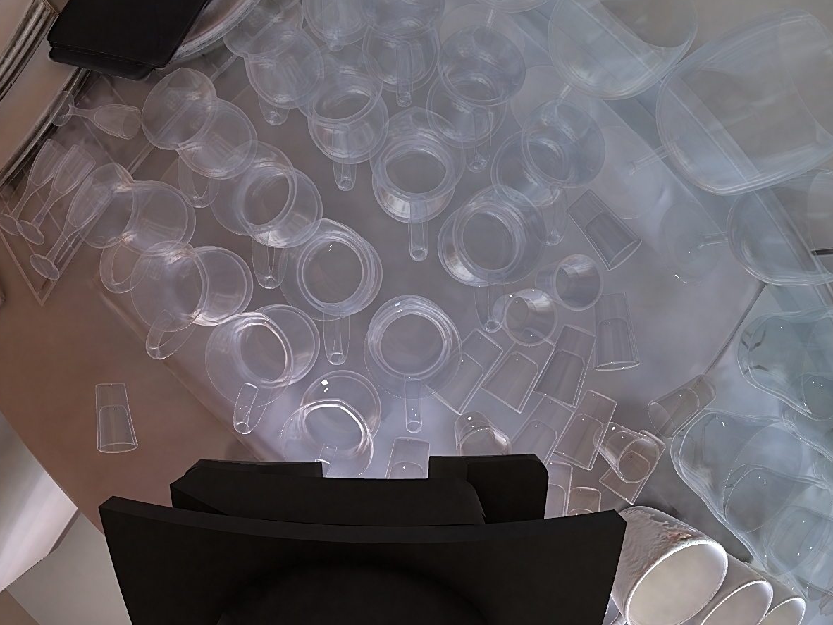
What's the planar correction from the current tool axis to the small stemmed glass at (70, 227) in inches? Just the number. Count right and down as positive.
(-9.6, -4.7)
After going 9 inches forward, am I still short of the small stemmed glass at (70, 227)?
no
Work out how far left or right the small clear glass at (613, 337) is from the claw. Use inches. Just the number. Positive means right.
+6.0
